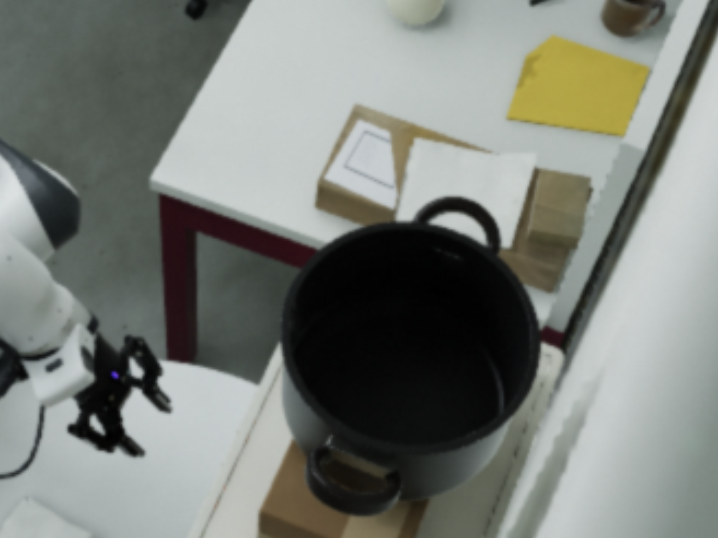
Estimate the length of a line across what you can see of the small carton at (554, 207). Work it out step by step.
Actual span ≈ 8.9 cm
Edge pixels: (532, 204), (584, 213)
Span in pixels = √((584 − 532)² + (213 − 204)²) = 53 px
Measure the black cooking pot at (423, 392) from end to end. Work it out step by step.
Actual span ≈ 26.3 cm
Edge pixels: (364, 227), (451, 489)
Span in pixels = √((451 − 364)² + (489 − 227)²) = 276 px
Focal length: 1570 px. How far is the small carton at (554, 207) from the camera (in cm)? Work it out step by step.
Depth = focal length × actual span ÷ span in pixels = 1570 × 8.9 ÷ 53 = 263.6 cm
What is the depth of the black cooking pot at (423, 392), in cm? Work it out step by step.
Depth = focal length × actual span ÷ span in pixels = 1570 × 26.3 ÷ 276 = 149.6 cm
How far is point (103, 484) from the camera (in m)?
2.561
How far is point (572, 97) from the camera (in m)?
2.906
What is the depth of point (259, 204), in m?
2.779
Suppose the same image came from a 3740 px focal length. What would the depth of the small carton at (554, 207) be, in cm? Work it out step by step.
Depth = focal length × actual span ÷ span in pixels = 3740 × 8.9 ÷ 53 = 628.0 cm
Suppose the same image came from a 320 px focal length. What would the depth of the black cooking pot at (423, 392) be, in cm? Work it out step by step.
Depth = focal length × actual span ÷ span in pixels = 320 × 26.3 ÷ 276 = 30.5 cm
